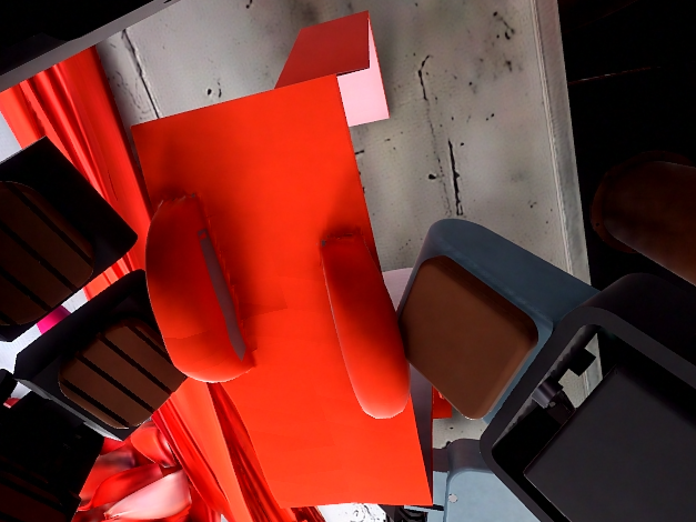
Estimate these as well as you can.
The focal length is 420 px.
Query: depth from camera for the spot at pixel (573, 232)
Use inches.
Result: 12 in.
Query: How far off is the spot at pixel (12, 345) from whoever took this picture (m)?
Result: 0.40 m.
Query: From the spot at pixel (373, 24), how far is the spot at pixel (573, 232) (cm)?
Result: 21 cm.
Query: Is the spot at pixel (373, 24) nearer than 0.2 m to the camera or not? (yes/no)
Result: No.
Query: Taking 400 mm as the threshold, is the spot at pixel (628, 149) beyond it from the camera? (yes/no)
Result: Yes.
